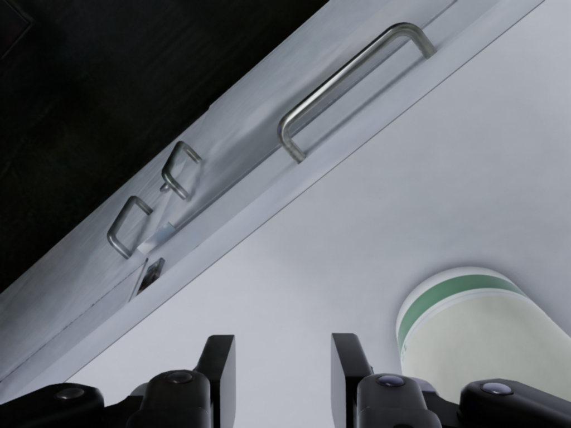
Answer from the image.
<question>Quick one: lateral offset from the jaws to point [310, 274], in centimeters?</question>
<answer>The sideways correction needed to align the end effector with point [310, 274] is 1.2cm to the right.</answer>
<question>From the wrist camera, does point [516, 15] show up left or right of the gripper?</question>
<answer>The side of the gripper that point [516, 15] is on is the right.</answer>
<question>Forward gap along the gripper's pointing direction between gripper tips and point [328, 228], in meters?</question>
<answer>The along-axis distance from the fingertips to point [328, 228] works out to 0.095m.</answer>
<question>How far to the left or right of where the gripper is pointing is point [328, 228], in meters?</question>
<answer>For the fingers to line up with point [328, 228], the hand should shift 0.019m to the right.</answer>
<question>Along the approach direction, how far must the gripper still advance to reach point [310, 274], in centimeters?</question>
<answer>To be level with point [310, 274], the gripper must still advance 10.3cm.</answer>
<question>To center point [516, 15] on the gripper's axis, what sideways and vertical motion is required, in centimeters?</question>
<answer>To line the gripper up with point [516, 15] in its own frame, it should move 9.0cm to the right and 11.6cm up.</answer>
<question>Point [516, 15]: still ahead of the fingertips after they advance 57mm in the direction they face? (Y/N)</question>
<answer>Y.</answer>
